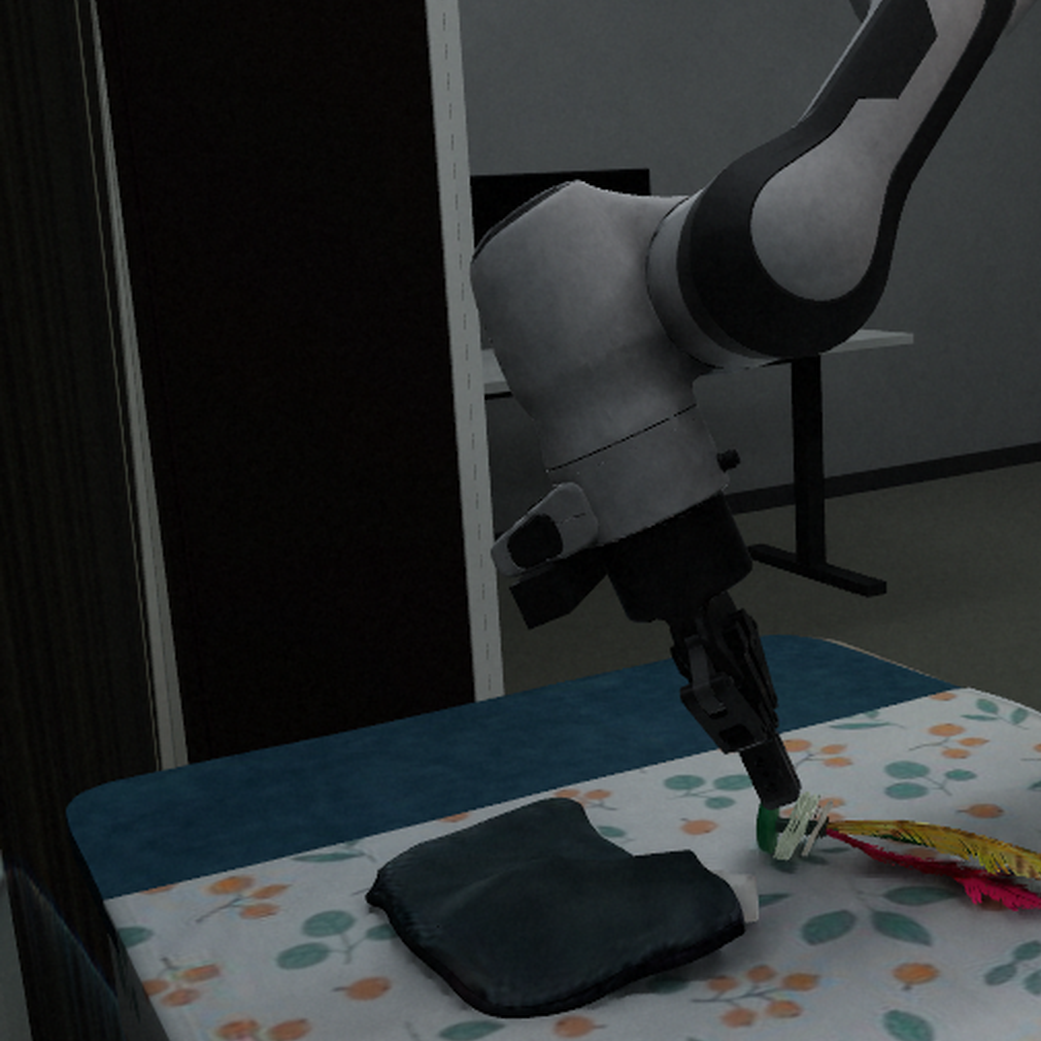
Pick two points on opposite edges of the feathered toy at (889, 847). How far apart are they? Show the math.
Actual size ≈ 15.8 cm
Opposite edges: (756, 817), (1013, 875)
Size in pixels = √((1013 − 756)² + (875 − 817)²) = 263 px
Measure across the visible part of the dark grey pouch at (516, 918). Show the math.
Actual size ≈ 16.4 cm
Opposite edges: (416, 955), (694, 855)
Size in pixels = √((694 − 416)² + (955 − 855)²) = 295 px
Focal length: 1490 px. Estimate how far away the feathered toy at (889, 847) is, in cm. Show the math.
Distance from the camera = focal length × actual size ÷ size in pixels = 1490 × 15.8 ÷ 263 = 89.5 cm
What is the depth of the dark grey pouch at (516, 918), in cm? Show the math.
Distance from the camera = focal length × actual size ÷ size in pixels = 1490 × 16.4 ÷ 295 = 82.8 cm
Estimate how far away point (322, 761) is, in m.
1.155
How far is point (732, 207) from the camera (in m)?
0.694
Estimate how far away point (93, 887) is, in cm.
97.2
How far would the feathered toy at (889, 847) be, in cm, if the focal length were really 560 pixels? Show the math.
Distance from the camera = focal length × actual size ÷ size in pixels = 560 × 15.8 ÷ 263 = 33.6 cm
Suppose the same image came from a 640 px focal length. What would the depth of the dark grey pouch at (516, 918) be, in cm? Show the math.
Distance from the camera = focal length × actual size ÷ size in pixels = 640 × 16.4 ÷ 295 = 35.6 cm
